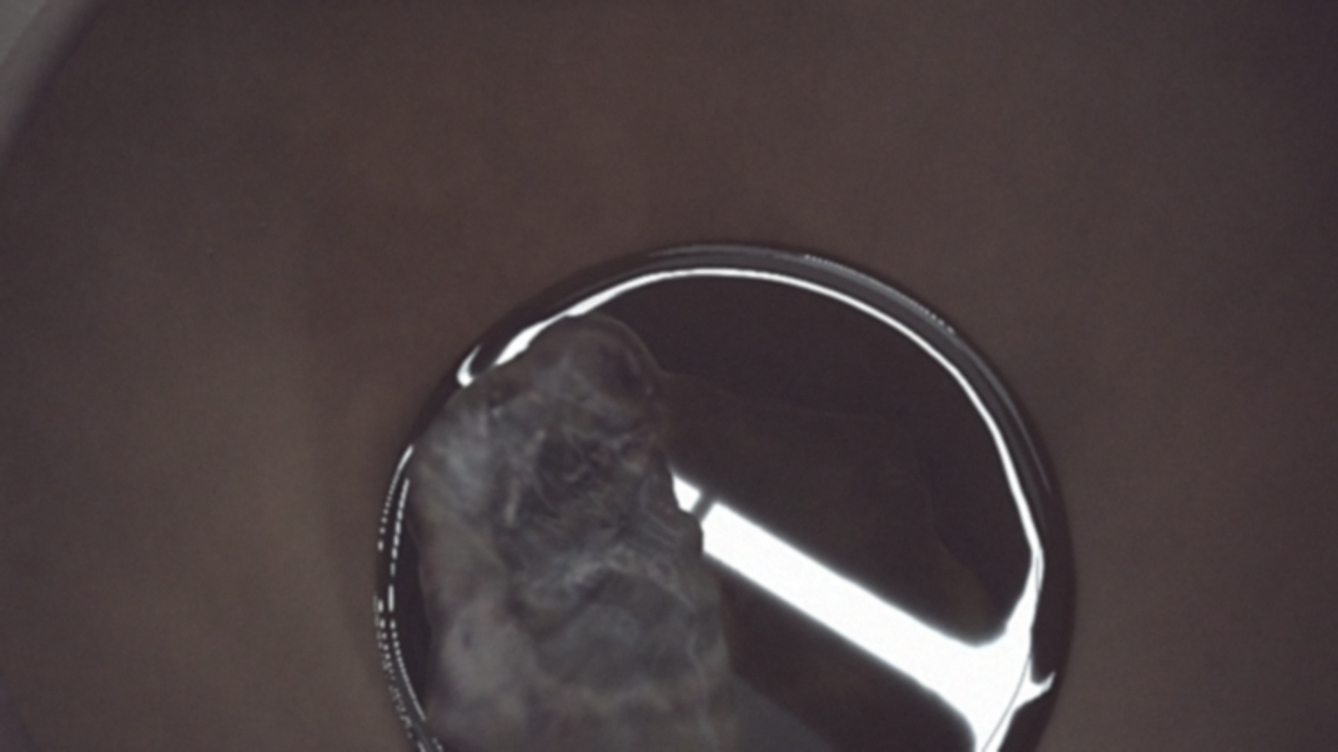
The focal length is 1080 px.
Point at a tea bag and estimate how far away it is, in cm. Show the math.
Location: (561, 561)
Endpoints: (420, 556), (701, 528)
Size in pixels = √((701 − 420)² + (556 − 528)²) = 282 px
True size ≈ 2.4 cm
Distance from the camera = focal length × true size ÷ size in pixels = 1080 × 2.4 ÷ 282 = 9.2 cm
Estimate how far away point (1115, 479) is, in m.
0.08
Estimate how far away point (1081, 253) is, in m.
0.08
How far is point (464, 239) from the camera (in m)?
0.09
